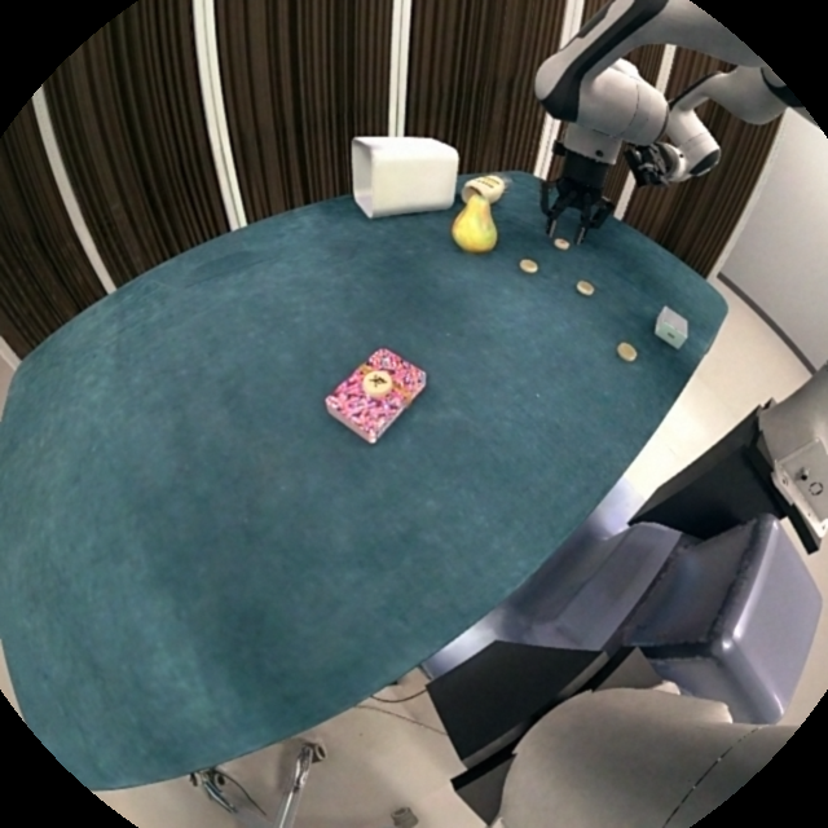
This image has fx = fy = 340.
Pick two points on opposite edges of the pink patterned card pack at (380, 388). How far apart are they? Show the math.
Actual size ≈ 8.4 cm
Opposite edges: (345, 425), (406, 362)
Apparent size = √((406 − 345)² + (425 − 362)²) = 88 px
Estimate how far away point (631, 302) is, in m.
0.46
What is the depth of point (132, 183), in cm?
56.1
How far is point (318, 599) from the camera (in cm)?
21.8
